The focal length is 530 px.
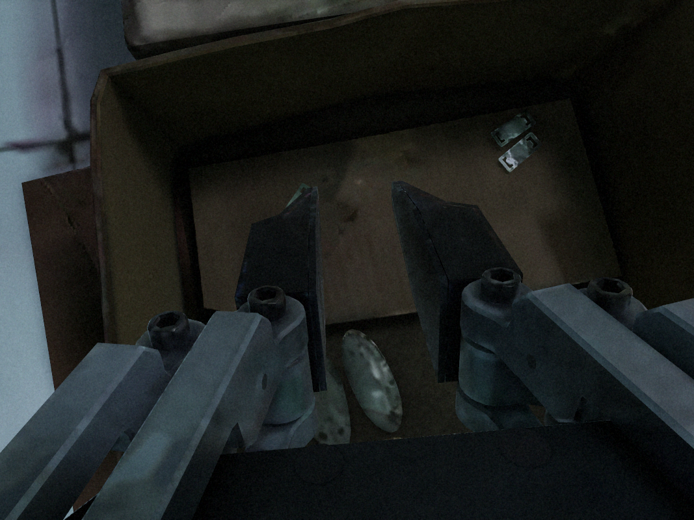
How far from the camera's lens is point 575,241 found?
33.8cm

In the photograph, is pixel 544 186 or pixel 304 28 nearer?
pixel 304 28

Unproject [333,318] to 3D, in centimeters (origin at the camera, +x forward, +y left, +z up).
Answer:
(31.8, 0.8, -3.5)

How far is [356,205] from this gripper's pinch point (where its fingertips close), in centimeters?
19.2

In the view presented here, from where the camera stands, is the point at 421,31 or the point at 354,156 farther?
the point at 354,156

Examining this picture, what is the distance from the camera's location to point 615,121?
329 mm

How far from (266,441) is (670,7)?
290mm

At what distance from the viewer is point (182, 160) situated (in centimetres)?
33.7

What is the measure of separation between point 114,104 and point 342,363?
197 mm

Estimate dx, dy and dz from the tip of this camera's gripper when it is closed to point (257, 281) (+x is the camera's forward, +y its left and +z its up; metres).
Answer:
(-0.054, 0.016, -0.020)

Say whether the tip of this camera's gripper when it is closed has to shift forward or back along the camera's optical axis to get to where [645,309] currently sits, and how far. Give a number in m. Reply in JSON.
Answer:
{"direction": "back", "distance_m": 0.068}

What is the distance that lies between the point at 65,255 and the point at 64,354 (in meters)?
0.062

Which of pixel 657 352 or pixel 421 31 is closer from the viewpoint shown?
pixel 657 352

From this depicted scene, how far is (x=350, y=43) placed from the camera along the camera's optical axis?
0.258 metres

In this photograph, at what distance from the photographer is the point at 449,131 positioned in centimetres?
34.1

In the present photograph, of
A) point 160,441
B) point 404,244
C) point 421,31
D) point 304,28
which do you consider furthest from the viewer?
point 421,31

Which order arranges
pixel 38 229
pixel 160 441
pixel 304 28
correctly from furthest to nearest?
pixel 38 229
pixel 304 28
pixel 160 441

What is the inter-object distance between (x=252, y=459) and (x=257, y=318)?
0.016m

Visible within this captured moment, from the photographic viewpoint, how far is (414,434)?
33.8 centimetres

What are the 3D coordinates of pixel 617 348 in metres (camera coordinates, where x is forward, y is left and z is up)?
(0.053, -0.026, -0.009)

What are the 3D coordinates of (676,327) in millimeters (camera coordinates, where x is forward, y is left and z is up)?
(57, -34, -7)

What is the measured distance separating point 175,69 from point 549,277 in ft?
0.799

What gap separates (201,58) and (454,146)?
173 millimetres

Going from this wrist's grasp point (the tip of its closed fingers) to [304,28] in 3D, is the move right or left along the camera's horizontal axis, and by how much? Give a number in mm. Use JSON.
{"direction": "left", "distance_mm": 21}

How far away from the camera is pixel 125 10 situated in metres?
0.235

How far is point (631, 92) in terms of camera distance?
1.010 ft

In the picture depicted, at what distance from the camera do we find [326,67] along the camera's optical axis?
27.8cm
